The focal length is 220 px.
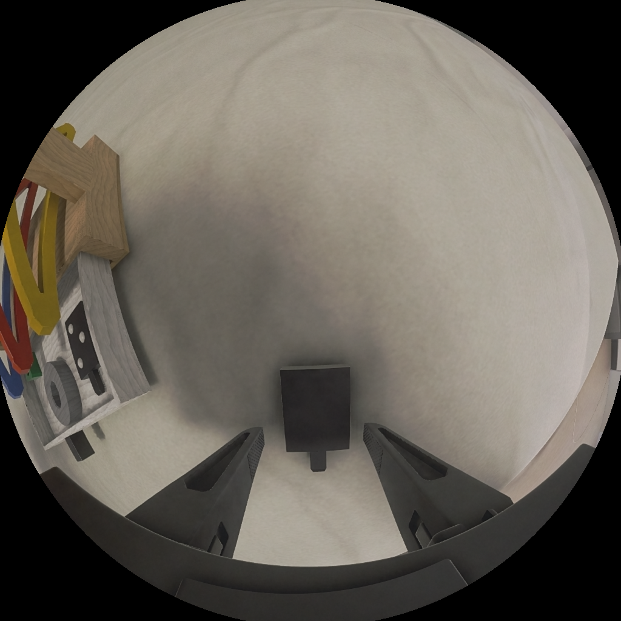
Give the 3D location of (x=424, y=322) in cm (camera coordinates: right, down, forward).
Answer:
(5.6, 0.6, 9.8)

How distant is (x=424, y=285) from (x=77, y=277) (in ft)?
0.72

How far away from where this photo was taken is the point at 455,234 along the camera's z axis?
0.323 ft

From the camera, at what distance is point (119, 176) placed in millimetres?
99

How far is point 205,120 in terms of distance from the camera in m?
0.10

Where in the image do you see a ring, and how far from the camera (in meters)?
(79, 399), 0.083 meters

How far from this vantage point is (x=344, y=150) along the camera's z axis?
0.10 meters

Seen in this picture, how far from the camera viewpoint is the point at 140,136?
0.10m

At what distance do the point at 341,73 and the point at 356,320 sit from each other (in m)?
0.20

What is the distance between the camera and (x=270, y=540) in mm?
97

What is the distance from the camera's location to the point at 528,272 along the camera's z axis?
0.326 ft

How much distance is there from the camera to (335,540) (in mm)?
97

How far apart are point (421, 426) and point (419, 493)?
75mm

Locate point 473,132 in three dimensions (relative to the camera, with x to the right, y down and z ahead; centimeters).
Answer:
(13.3, -14.5, 9.9)

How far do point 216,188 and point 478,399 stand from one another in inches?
7.78
